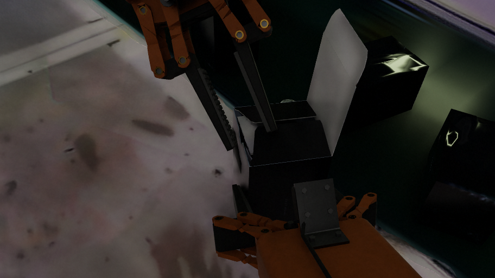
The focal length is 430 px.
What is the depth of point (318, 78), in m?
0.358
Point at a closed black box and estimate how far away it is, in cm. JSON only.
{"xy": [454, 183], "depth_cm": 40.5}
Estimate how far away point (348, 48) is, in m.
0.306
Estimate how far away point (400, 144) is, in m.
0.532
